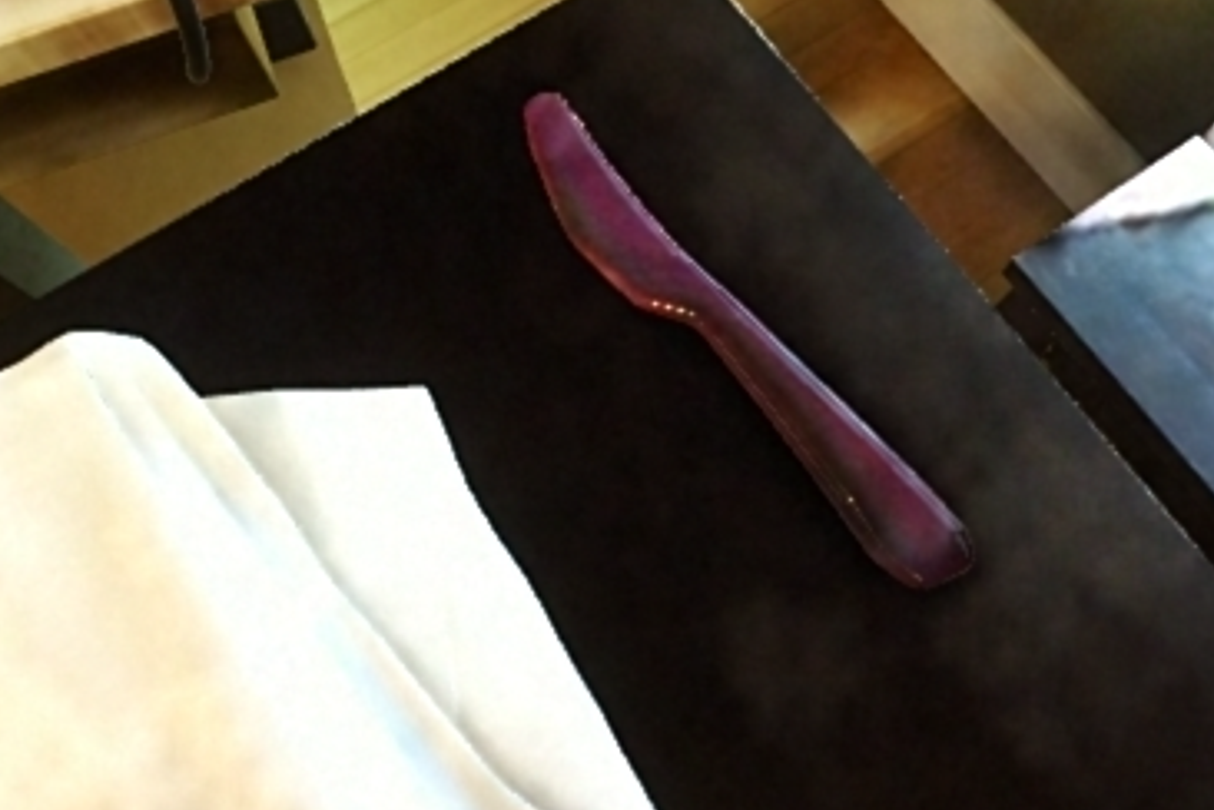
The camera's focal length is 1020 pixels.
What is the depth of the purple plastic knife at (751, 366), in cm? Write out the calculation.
Actual size ≈ 17.1 cm
Edge pixels: (527, 128), (951, 577)
Apparent size = √((951 − 527)² + (577 − 128)²) = 618 px
Depth = focal length × actual size ÷ apparent size = 1020 × 17.1 ÷ 618 = 28.2 cm
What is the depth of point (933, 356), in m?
0.279
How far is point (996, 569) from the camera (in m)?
0.262
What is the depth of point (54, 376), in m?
0.240
